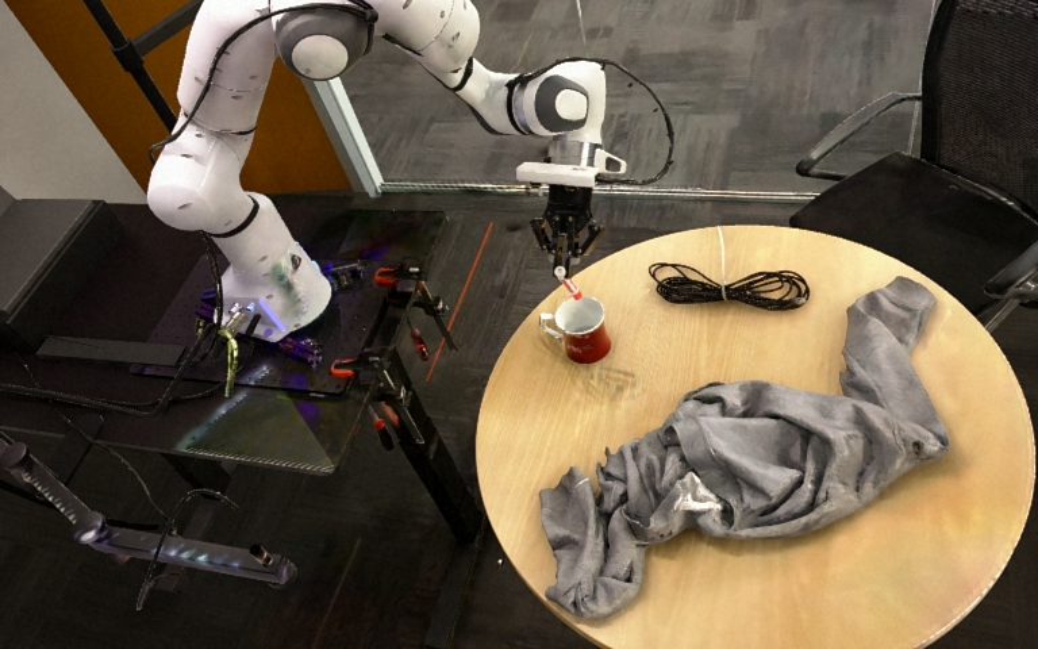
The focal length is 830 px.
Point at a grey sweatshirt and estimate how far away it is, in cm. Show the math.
Position in the image: (721, 433)
Edges: (555, 572), (916, 372)
Apparent span = √((916 − 555)² + (572 − 372)²) = 413 px
Physical span ≈ 69.1 cm
Depth = focal length × physical span ÷ apparent span = 830 × 69.1 ÷ 413 = 138.9 cm
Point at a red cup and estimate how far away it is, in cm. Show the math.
Position in the image: (575, 326)
Edges: (564, 302), (595, 362)
Apparent span = √((595 − 564)² + (362 − 302)²) = 68 px
Physical span ≈ 12.7 cm
Depth = focal length × physical span ÷ apparent span = 830 × 12.7 ÷ 68 = 155.0 cm
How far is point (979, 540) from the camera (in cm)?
121.6
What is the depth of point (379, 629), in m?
2.131
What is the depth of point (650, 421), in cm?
147.0
